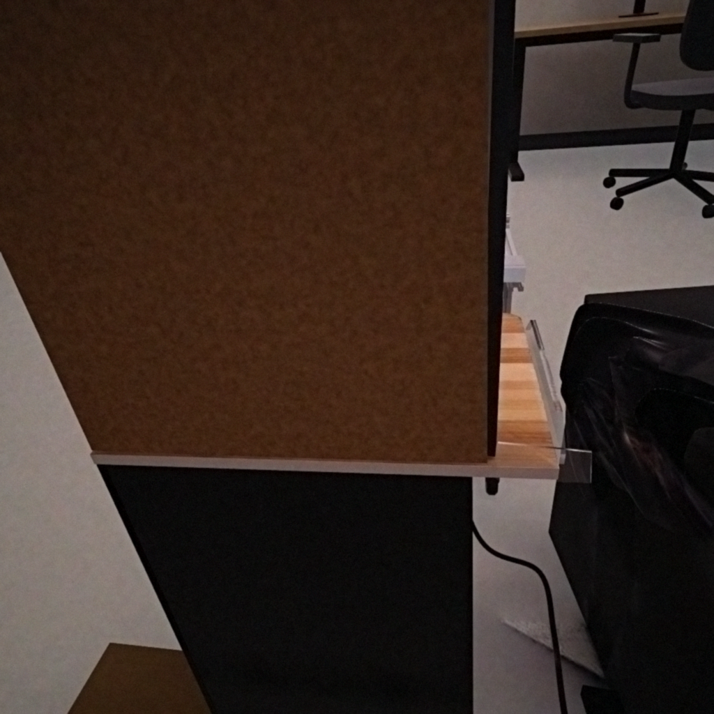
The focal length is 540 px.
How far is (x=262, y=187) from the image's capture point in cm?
32.4

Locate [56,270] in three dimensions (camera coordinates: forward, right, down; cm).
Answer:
(37.7, -21.1, -6.0)

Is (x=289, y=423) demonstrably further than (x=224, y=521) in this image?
No

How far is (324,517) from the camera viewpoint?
477 millimetres

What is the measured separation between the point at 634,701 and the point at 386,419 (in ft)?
1.931

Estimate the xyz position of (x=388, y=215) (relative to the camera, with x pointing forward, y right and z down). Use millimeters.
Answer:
(323, 19, -85)

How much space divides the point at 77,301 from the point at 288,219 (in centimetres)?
17.5

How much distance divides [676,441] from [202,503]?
44.4 cm

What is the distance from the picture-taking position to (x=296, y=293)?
0.360 metres

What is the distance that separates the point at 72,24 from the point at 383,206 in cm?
19.5

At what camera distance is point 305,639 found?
1.930 feet

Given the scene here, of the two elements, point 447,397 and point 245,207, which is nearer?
point 245,207

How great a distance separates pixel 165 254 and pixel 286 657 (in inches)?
19.18

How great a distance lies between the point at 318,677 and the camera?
62.9cm

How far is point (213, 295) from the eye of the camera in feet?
1.213

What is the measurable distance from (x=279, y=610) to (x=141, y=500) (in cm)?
19.1

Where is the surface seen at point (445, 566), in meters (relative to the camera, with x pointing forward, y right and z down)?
(0.491, 0.081, 0.192)

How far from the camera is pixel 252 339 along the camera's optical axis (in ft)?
1.263

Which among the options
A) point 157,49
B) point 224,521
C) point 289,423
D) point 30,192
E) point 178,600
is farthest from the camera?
point 178,600

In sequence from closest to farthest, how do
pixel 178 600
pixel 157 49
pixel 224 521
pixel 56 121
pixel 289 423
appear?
pixel 157 49, pixel 56 121, pixel 289 423, pixel 224 521, pixel 178 600

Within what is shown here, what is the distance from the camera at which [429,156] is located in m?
0.302

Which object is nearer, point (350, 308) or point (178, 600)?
point (350, 308)

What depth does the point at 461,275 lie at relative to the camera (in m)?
0.338
